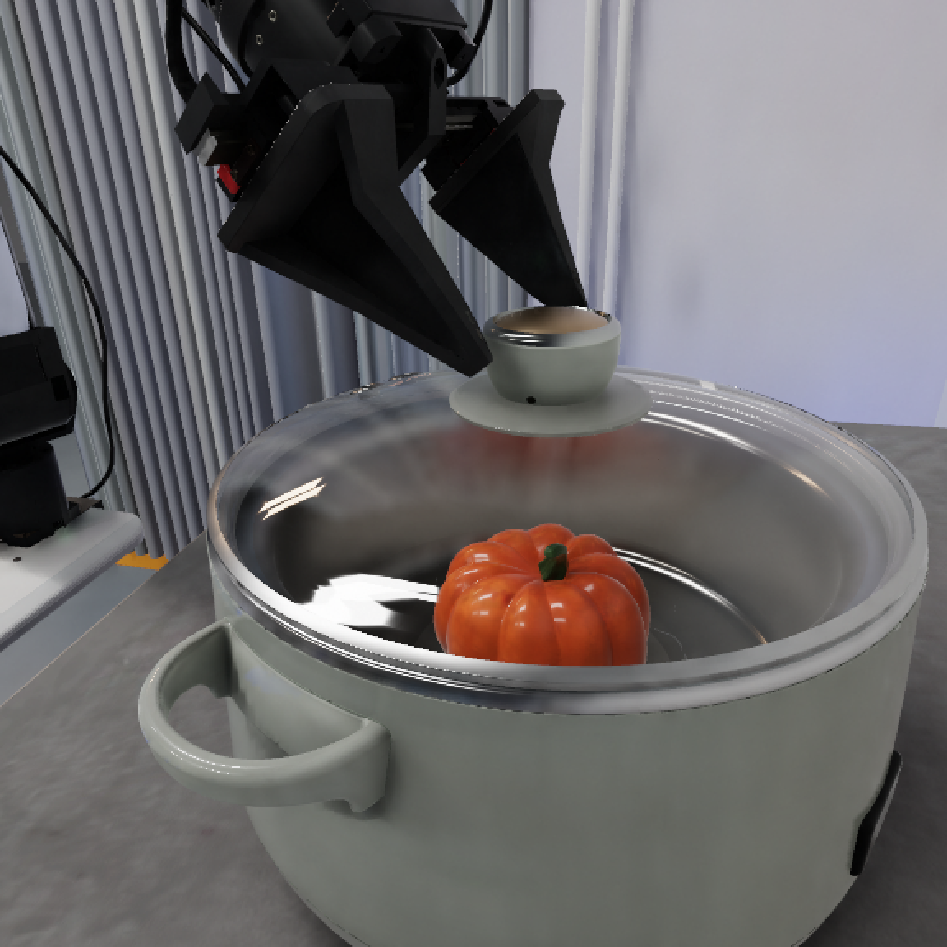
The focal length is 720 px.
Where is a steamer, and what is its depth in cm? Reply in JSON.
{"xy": [645, 854], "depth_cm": 17.1}
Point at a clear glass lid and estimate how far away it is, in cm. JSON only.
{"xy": [696, 530], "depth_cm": 18.6}
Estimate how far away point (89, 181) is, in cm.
150.5
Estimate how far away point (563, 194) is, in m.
1.263
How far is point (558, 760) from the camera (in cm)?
16.2
